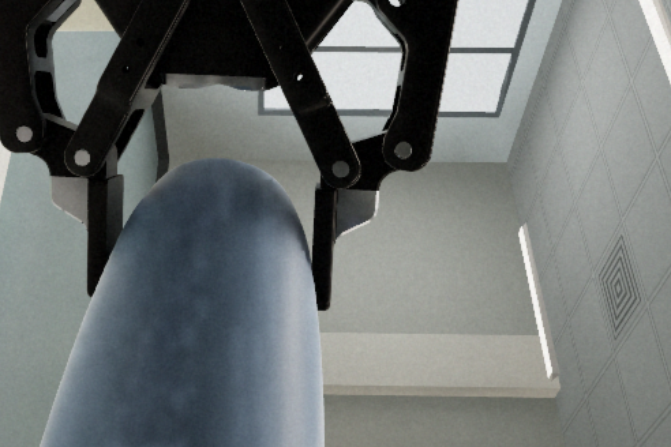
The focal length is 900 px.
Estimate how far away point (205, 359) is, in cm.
21.8
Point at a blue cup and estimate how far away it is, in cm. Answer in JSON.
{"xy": [224, 398], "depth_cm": 21.1}
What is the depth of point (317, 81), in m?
0.26
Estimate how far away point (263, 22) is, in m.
0.26
